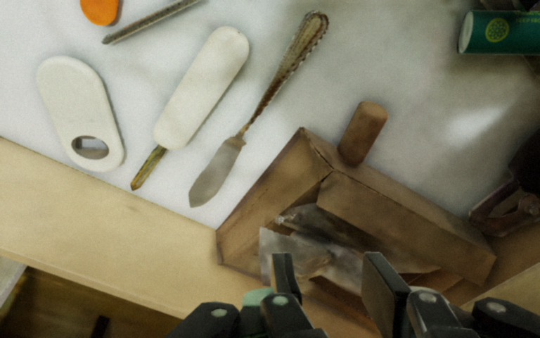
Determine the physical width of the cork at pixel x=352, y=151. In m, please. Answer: 0.023 m
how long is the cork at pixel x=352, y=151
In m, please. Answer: 0.049 m
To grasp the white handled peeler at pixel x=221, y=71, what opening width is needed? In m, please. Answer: 0.029 m
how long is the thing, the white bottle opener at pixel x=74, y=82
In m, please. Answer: 0.101 m
